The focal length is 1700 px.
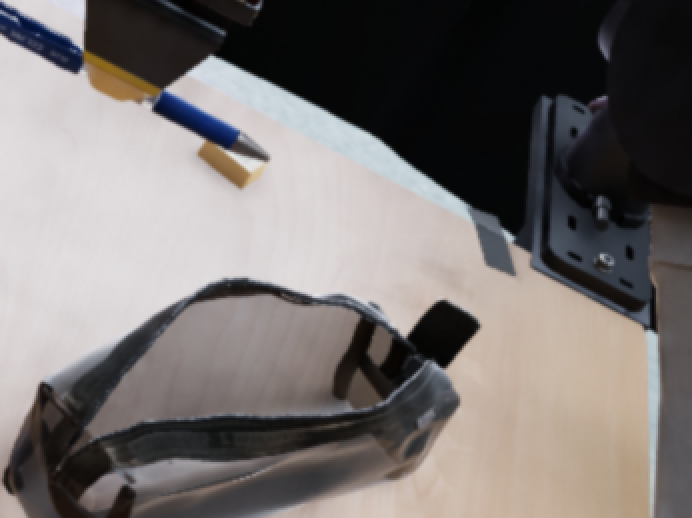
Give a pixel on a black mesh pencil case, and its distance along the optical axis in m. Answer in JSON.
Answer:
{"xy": [155, 439], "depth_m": 0.634}

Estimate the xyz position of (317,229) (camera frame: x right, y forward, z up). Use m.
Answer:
(-0.016, 0.912, 0.016)

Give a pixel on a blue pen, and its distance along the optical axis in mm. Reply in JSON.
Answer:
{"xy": [41, 37], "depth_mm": 705}

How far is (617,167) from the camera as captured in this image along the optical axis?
1.031 meters

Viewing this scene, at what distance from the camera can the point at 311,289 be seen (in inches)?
34.22

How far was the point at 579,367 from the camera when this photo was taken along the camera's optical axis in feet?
3.070

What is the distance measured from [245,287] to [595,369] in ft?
0.967

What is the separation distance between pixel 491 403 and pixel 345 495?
0.436 feet

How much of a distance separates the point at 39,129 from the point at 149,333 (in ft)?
0.742

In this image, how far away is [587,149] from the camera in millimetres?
1044

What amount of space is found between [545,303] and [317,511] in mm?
265

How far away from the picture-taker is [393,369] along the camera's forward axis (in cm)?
78.8

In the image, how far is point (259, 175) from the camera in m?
0.912

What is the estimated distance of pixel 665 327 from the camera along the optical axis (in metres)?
0.491

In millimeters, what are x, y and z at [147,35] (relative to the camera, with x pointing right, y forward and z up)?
(-79, 673, 89)

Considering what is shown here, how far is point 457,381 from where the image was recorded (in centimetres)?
87.2
